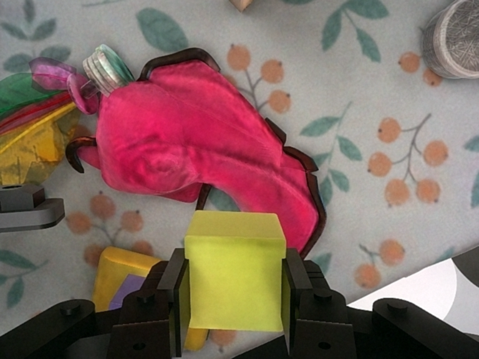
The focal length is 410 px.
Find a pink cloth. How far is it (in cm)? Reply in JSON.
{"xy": [166, 118], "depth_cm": 29.4}
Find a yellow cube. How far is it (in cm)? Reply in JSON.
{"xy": [252, 260], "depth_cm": 14.0}
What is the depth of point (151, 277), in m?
0.135
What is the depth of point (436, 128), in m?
0.329
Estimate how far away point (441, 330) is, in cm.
9.4
